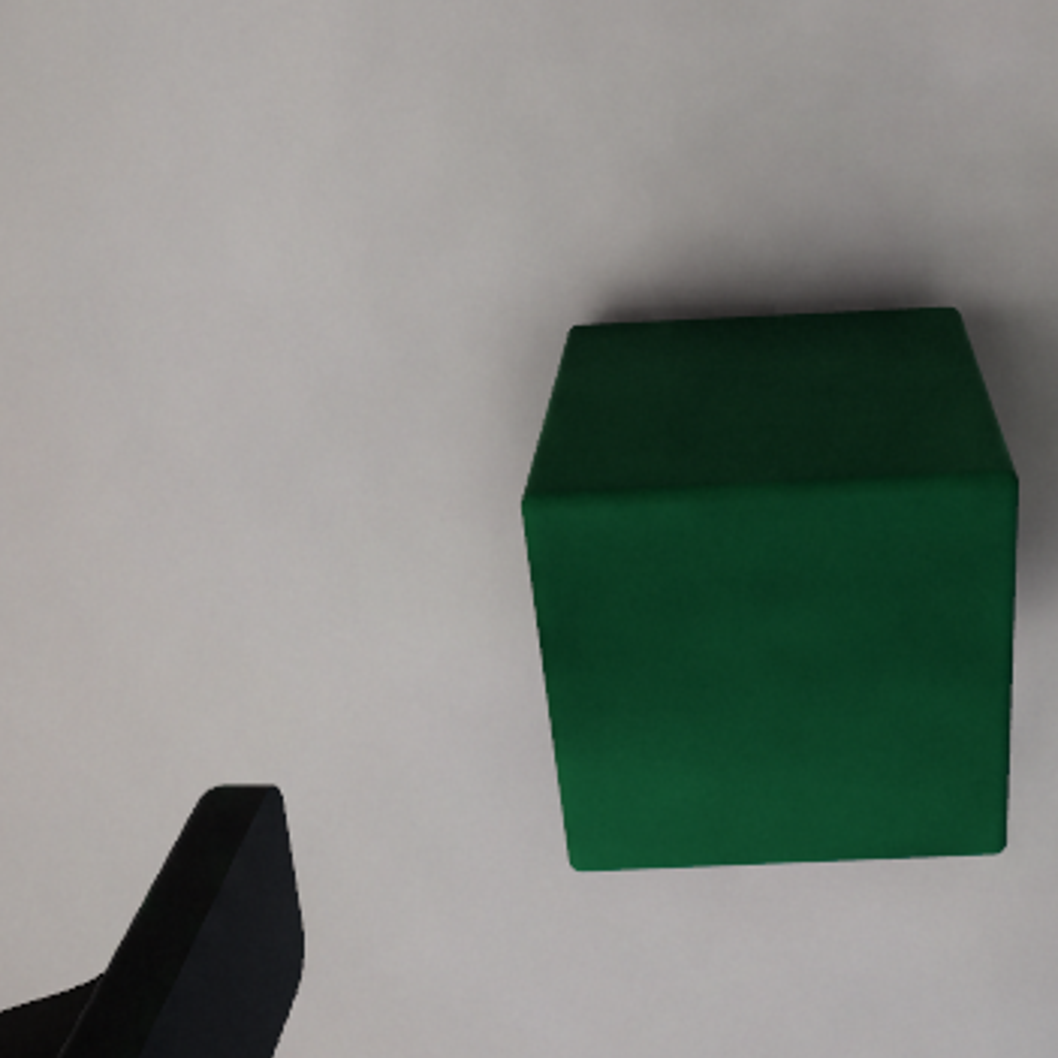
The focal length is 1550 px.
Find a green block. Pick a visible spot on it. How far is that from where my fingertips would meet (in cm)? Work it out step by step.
Where the fingertips would meet: pixel (765, 774), depth ≈ 15.4 cm
Green block: pixel (779, 601), depth ≈ 16.0 cm
Ahead = object depth − fingertip depth = 16.0 − 15.4 = 0.6 cm
Right of the fingertips ≈ 0.1 cm
Down from the fingertips ≈ -1.7 cm
Straight-line distance = √(ahead² + right² + down²) = √(0.6² + 0.1² + (-1.7)²) = 1.8 cm
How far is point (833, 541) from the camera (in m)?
0.157
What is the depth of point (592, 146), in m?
0.192
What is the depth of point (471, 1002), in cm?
25.0
